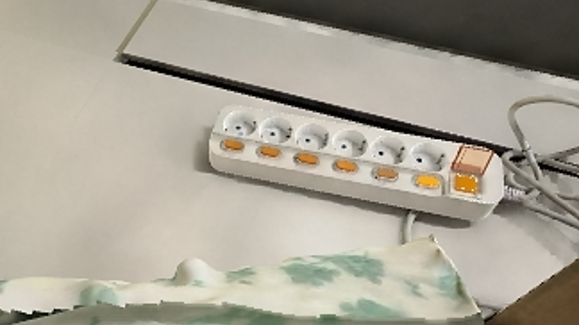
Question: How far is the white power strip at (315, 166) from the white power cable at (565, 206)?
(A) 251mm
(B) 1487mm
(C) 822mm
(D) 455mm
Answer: (A) 251mm

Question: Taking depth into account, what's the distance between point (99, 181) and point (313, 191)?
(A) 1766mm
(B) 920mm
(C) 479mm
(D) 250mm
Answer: (D) 250mm

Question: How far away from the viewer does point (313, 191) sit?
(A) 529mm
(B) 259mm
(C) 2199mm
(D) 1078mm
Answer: (A) 529mm

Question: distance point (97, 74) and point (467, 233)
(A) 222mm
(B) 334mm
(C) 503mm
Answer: (C) 503mm

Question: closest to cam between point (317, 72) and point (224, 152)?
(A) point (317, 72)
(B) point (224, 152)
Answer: (B) point (224, 152)

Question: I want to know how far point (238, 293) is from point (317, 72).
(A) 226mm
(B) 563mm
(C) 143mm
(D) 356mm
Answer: (B) 563mm

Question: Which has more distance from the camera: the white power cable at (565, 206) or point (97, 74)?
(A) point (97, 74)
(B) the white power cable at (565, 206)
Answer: (A) point (97, 74)

